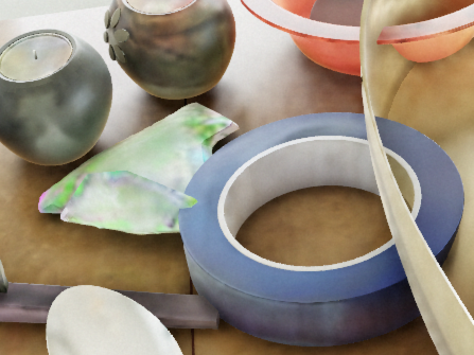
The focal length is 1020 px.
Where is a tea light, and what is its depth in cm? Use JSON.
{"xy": [22, 56], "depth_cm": 47.7}
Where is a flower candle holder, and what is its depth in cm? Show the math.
Pixel: (55, 127)
Edges: (17, 154), (76, 36)
Apparent size = sqrt((76 - 17)^2 + (154 - 36)^2) = 132 px
Physical size ≈ 6.1 cm
Distance = focal length * physical size / apparent size = 1020 * 6.1 / 132 = 47.1 cm
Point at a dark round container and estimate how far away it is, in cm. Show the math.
Pixel: (203, 33)
Edges: (108, 49), (234, 49)
Apparent size = 234 - 108 = 126 px
Physical size ≈ 6.2 cm
Distance = focal length * physical size / apparent size = 1020 * 6.2 / 126 = 50.2 cm
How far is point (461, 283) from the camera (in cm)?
37.7
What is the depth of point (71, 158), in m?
0.488
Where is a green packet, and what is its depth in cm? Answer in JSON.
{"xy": [107, 197], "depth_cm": 43.3}
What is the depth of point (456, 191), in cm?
40.6
